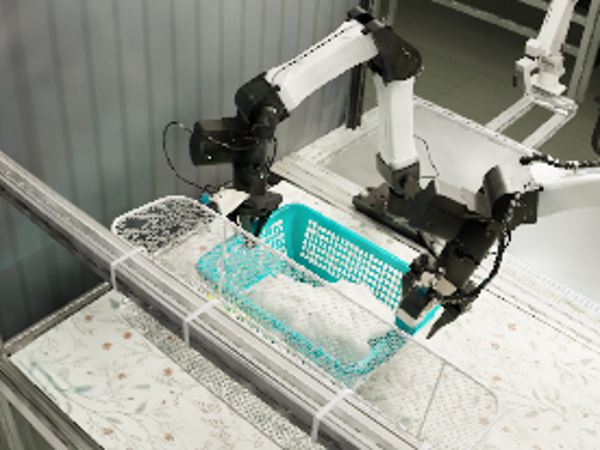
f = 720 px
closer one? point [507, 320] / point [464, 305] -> I'd say point [464, 305].
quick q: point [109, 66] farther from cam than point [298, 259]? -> nope
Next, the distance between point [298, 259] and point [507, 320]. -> Around 40.2 centimeters, point to point.
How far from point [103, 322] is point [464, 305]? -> Roughly 60.4 centimeters in a straight line.
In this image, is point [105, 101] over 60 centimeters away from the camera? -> yep
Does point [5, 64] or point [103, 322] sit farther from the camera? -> I think point [103, 322].
